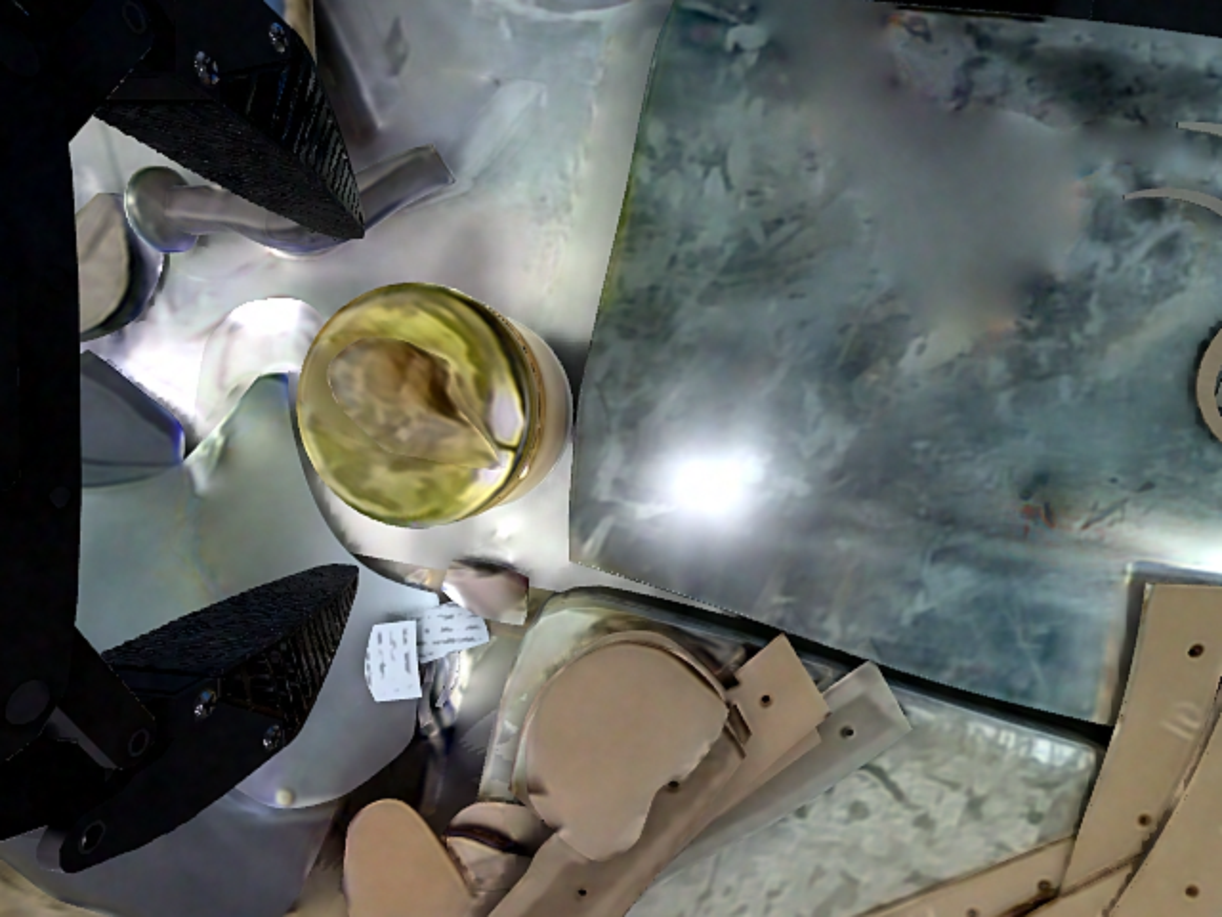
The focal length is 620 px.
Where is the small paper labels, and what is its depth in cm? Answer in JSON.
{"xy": [392, 650], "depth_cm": 28.8}
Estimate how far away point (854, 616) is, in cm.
24.6
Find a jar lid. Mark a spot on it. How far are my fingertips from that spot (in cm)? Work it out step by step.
Where the fingertips would meet: pixel (377, 405), depth ≈ 19.9 cm
Jar lid: pixel (422, 360), depth ≈ 20.4 cm
Ahead = object depth − fingertip depth = 20.4 − 19.9 = 0.5 cm
Right of the fingertips ≈ 1.3 cm
Down from the fingertips ≈ -1.5 cm
Straight-line distance = √(ahead² + right² + down²) = √(0.5² + 1.3² + (-1.5)²) = 2.0 cm
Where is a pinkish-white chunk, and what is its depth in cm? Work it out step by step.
Pixel: (468, 583)
Edge pixels: (445, 576), (526, 603)
Span in the image = √((526 − 445)² + (603 − 576)²) = 85 px
Physical span ≈ 4.0 cm
Distance = focal length × physical span / span in the image = 620 × 4.0 / 85 = 29.2 cm
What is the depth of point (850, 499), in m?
0.245
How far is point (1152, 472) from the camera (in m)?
0.233
